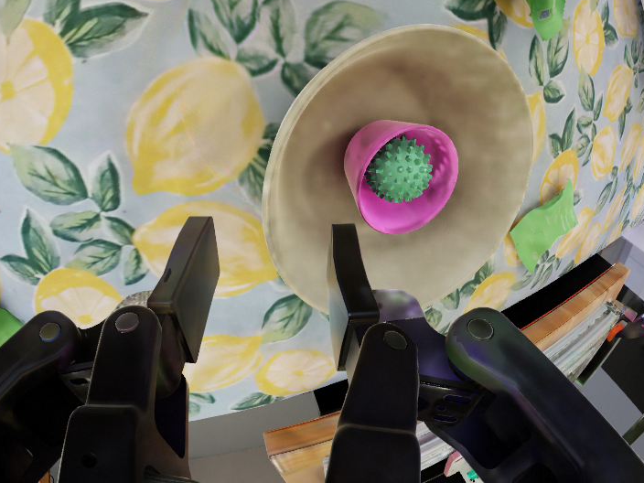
the green spiky ball forward separation from the gripper tips along the gripper's pointing direction: 6.1 centimeters.
forward gap from the fingertips along the gripper's pointing direction to the green packet at (538, 220): 14.4 centimeters.
claw tip to pixel (602, 70) distance: 37.8 centimeters.
pixel (498, 121) axial distance ahead of gripper: 7.1 centimeters.
Image up/down needed from the tool axis for pixel (24, 69): Up.
the green packet at (538, 220) left/right from fingers: Right: 23.8 centimeters.
viewer distance to pixel (24, 69): 11.3 centimeters.
